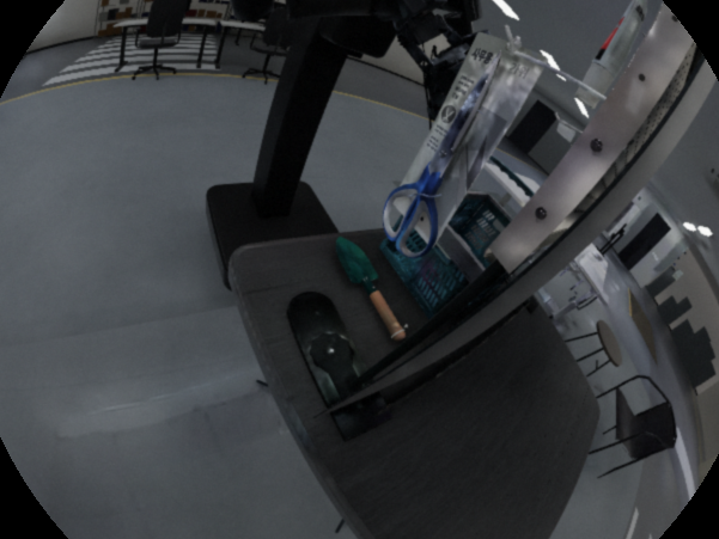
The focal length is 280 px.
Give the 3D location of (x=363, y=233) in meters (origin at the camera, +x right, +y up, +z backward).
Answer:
(0.007, 0.074, -0.566)

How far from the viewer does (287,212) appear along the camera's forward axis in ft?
4.019

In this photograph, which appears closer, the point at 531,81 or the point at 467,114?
the point at 531,81

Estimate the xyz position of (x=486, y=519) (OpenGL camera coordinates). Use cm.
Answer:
(19.2, -38.4, -26.7)

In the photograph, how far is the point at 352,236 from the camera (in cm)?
54.8

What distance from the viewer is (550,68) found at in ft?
0.387

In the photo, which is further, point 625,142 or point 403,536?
point 403,536

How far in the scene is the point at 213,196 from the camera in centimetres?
113.1

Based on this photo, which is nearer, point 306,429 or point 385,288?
point 306,429

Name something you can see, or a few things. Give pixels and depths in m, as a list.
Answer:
- pegboard display [554,210]: 0.120 m

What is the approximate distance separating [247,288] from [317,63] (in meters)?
0.761

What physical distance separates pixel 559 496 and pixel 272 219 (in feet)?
4.487

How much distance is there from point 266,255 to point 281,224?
2.652ft

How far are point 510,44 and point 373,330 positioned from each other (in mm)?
401

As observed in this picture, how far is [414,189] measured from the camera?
235 millimetres

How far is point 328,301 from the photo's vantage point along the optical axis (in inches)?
16.52

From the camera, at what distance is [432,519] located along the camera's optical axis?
25.5 cm

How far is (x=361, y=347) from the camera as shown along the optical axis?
398 millimetres
